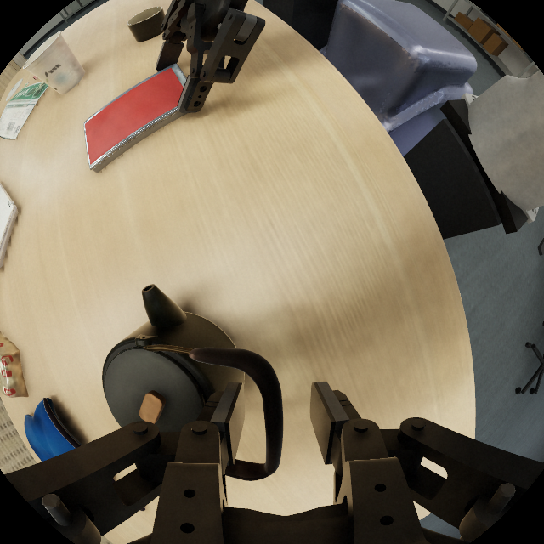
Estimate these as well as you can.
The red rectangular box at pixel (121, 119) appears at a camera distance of 15.8cm.
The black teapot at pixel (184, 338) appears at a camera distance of 12.0cm.
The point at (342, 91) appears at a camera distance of 17.4cm.
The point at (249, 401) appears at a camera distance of 16.2cm.
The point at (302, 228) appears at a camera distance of 16.8cm.
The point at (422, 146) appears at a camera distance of 23.6cm.
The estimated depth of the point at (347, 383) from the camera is 16.3cm.
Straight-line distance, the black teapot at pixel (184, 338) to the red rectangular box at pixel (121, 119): 21.4cm.
